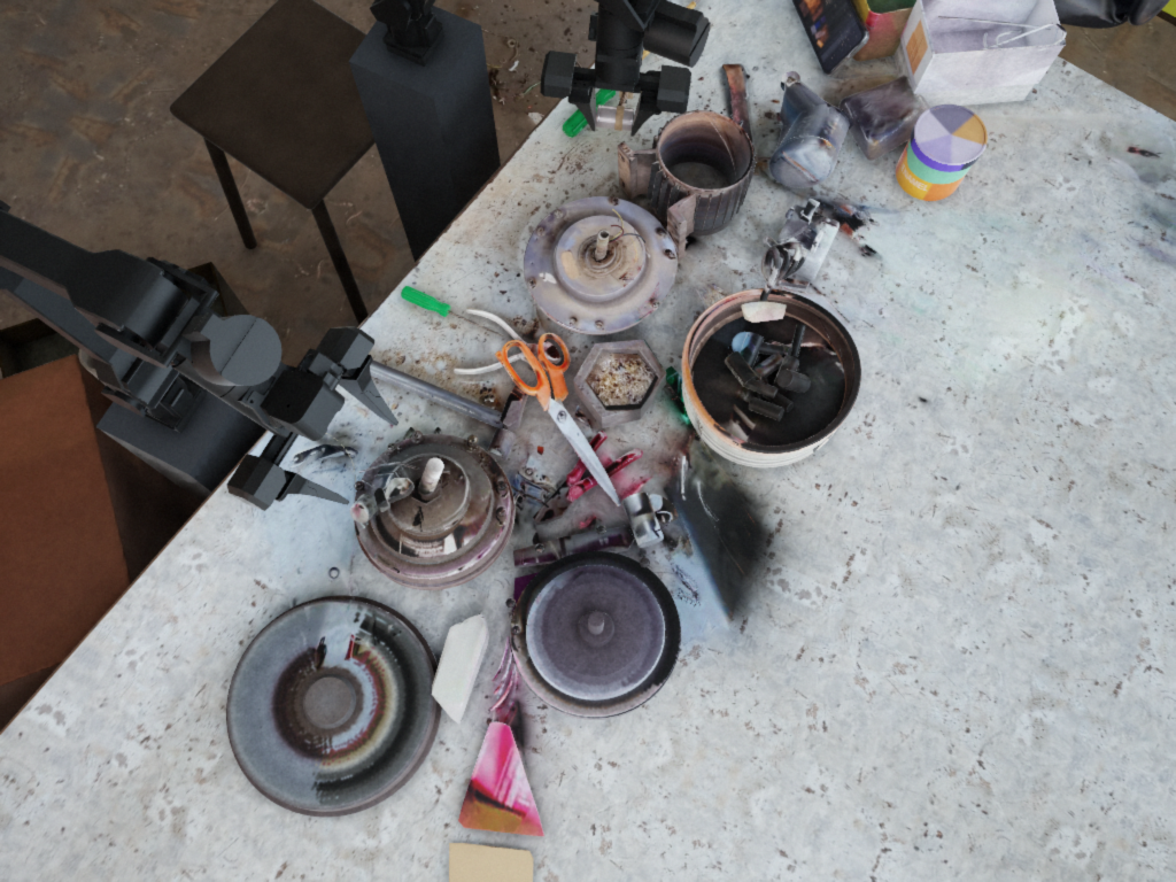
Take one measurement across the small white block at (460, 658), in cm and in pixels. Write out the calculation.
Actual size ≈ 10.9 cm
Edge pixels: (444, 709), (475, 615)
Size in the image = √((475 - 444)² + (709 - 615)²) = 99 px
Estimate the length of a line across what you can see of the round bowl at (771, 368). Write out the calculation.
Actual size ≈ 21.9 cm
Edge pixels: (708, 445), (822, 306)
Size in the image = √((822 - 708)² + (445 - 306)²) = 180 px
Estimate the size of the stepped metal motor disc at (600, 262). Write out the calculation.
Actual size ≈ 19.5 cm
Edge pixels: (537, 305), (660, 223)
Size in the image = √((660 - 537)² + (305 - 223)²) = 148 px
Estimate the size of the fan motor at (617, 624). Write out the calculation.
Actual size ≈ 19.2 cm
Edge pixels: (519, 673), (672, 597)
Size in the image = √((672 - 519)² + (673 - 597)²) = 171 px
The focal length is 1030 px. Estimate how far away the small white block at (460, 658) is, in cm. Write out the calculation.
Distance from the camera = focal length × actual size / size in the image = 1030 × 10.9 / 99 = 113.4 cm
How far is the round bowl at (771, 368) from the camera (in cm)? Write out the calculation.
Distance from the camera = focal length × actual size / size in the image = 1030 × 21.9 / 180 = 125.3 cm
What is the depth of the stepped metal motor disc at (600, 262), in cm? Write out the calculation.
Distance from the camera = focal length × actual size / size in the image = 1030 × 19.5 / 148 = 135.7 cm
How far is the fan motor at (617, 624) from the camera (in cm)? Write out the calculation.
Distance from the camera = focal length × actual size / size in the image = 1030 × 19.2 / 171 = 115.6 cm
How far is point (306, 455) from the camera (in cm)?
128.2
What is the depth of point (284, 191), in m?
1.806
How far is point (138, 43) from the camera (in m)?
2.496
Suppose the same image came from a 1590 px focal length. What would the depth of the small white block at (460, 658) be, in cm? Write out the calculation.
Distance from the camera = focal length × actual size / size in the image = 1590 × 10.9 / 99 = 175.1 cm
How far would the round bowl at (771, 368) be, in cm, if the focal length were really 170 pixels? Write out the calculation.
Distance from the camera = focal length × actual size / size in the image = 170 × 21.9 / 180 = 20.7 cm
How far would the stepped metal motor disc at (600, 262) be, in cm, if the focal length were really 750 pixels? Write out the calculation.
Distance from the camera = focal length × actual size / size in the image = 750 × 19.5 / 148 = 98.8 cm
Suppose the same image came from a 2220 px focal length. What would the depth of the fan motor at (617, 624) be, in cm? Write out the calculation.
Distance from the camera = focal length × actual size / size in the image = 2220 × 19.2 / 171 = 249.3 cm
